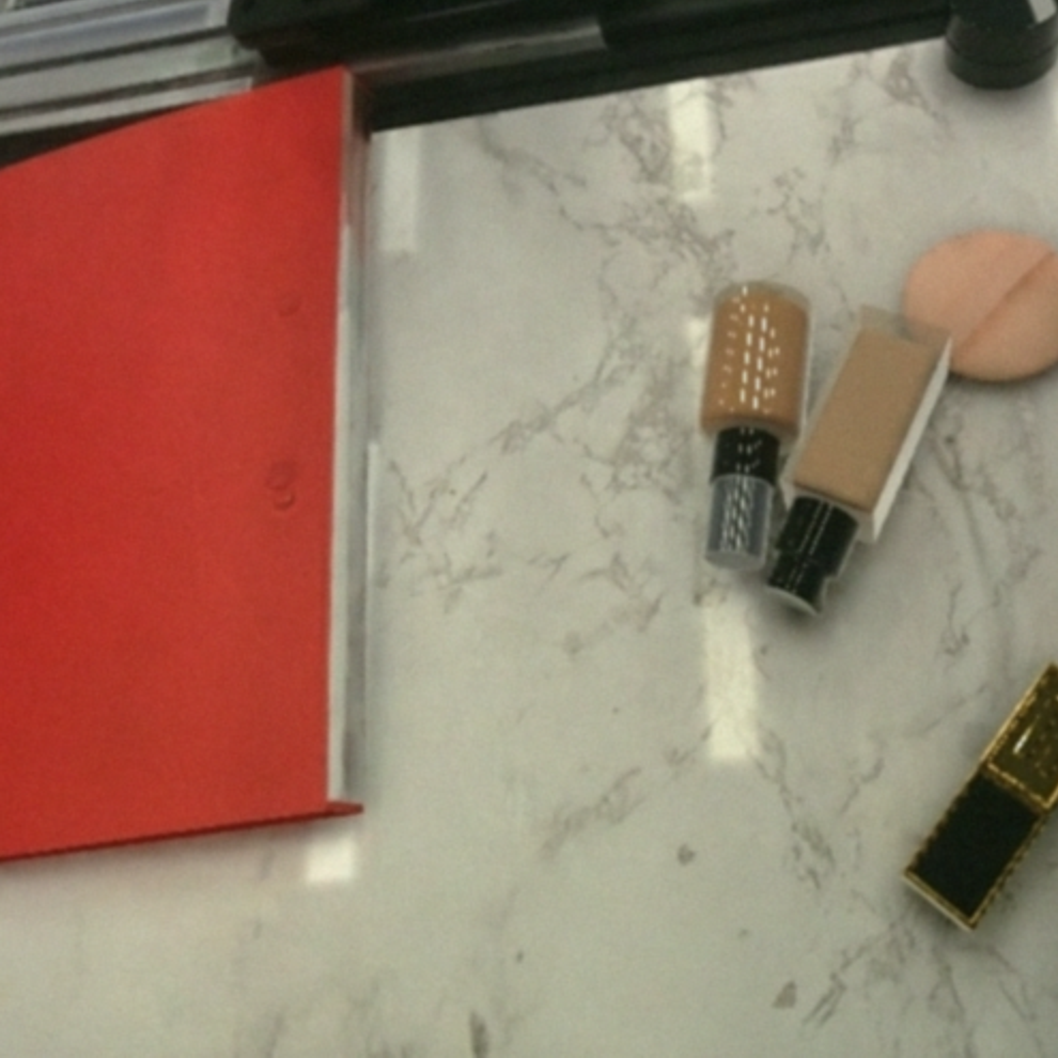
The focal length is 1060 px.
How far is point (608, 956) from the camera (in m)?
0.32
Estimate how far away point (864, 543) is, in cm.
35.6
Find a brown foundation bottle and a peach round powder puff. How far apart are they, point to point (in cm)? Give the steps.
Brown foundation bottle: pixel (772, 405), depth ≈ 34.6 cm
Peach round powder puff: pixel (979, 285), depth ≈ 37.5 cm
Offset across the image ≈ 8.8 cm
Depth offset = 37.5 - 34.6 = 2.9 cm
Total distance = sqrt(offset across the image^2 + depth offset^2) = sqrt(8.8^2 + 2.9^2) = 9.3 cm
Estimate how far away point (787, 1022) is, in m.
0.30
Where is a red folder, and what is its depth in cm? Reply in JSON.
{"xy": [26, 481], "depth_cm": 42.3}
